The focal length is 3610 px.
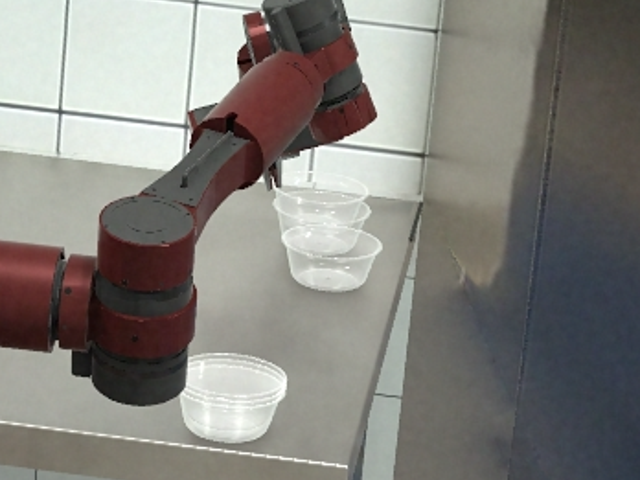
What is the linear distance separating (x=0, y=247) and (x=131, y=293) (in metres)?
0.124

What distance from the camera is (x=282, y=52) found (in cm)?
334.8

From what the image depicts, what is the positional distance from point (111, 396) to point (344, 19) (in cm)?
69.3

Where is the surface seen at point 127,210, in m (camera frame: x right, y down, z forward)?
(-0.165, -0.025, 3.108)

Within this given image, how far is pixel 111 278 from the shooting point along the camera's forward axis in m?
3.090

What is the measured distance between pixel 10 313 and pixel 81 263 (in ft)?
0.250

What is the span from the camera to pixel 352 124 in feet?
11.182

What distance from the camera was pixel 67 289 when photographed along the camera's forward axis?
10.190 feet

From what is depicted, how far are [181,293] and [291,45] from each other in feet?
1.173

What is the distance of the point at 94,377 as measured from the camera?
3.161m

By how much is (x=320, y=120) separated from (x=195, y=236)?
0.309 metres

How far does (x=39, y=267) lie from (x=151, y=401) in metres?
0.155

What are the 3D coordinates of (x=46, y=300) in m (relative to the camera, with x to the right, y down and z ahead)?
(-0.235, 0.052, 3.101)

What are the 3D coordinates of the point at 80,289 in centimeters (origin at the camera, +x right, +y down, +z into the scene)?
(-20.7, 4.3, 310.6)

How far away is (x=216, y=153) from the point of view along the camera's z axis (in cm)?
320.3

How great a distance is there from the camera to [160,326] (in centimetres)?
310.1

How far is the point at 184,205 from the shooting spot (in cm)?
312.6

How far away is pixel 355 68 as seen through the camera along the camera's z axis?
3.408 m
